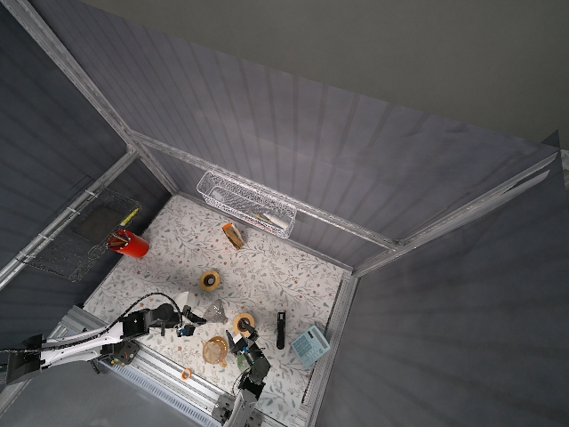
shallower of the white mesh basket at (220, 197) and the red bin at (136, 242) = the white mesh basket
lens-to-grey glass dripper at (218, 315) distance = 0.892 metres
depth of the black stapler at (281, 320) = 0.985 metres
